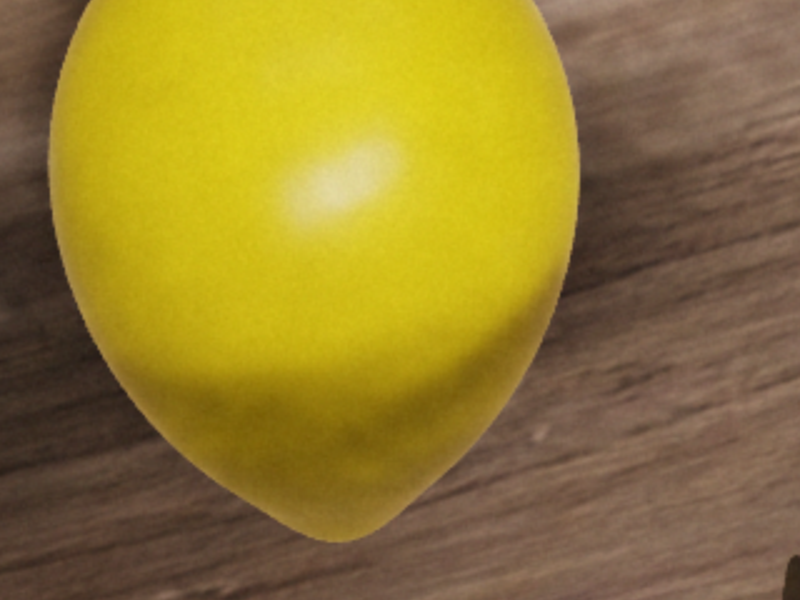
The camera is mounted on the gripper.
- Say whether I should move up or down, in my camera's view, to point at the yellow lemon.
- up
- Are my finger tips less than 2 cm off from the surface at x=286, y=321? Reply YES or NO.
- NO
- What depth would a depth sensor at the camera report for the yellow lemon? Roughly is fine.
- 14 cm
